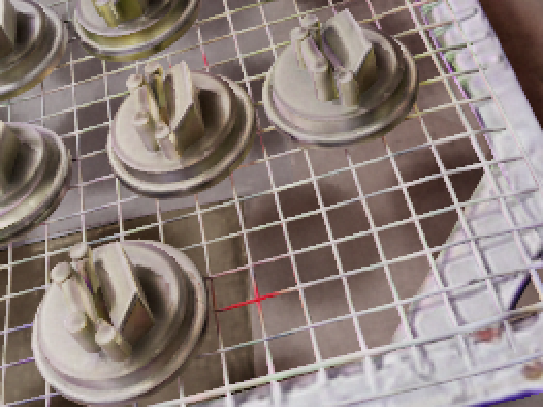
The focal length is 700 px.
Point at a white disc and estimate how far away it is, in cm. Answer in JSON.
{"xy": [162, 317], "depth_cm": 24.5}
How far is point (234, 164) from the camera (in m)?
0.287
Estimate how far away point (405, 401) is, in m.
0.229
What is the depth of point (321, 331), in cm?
31.3
